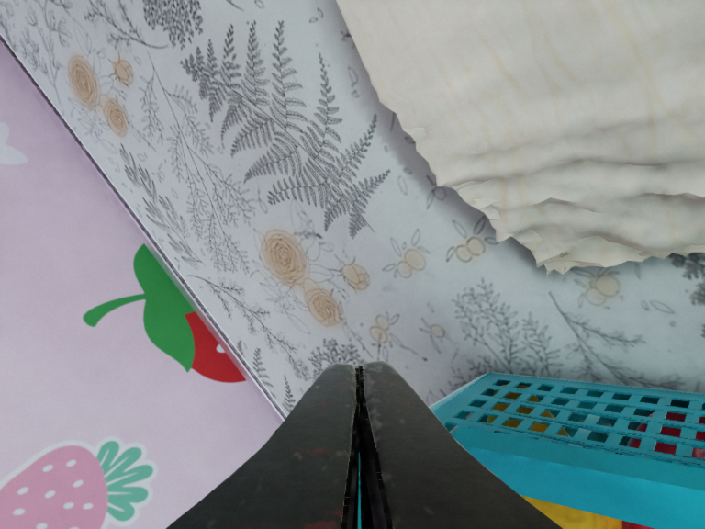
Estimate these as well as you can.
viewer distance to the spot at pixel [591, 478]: 5.5 inches
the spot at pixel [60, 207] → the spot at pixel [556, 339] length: 15.8 inches
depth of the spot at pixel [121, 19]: 13.3 inches
